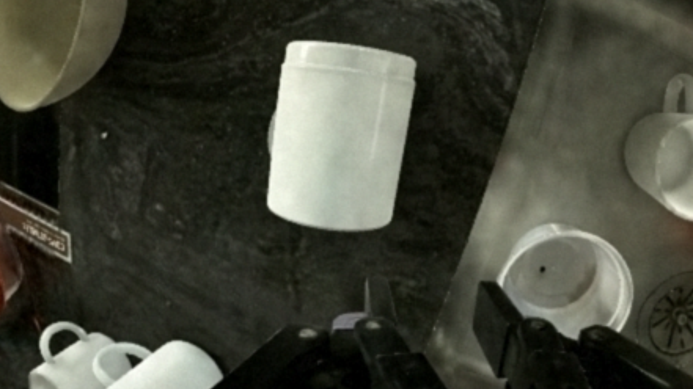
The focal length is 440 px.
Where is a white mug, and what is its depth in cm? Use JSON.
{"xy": [332, 127], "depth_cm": 19.3}
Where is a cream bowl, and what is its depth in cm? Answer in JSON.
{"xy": [29, 57], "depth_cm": 26.9}
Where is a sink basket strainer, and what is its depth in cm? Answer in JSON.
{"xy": [687, 316], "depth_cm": 39.0}
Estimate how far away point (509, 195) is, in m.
0.383
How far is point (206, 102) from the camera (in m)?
0.278
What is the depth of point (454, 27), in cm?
22.1
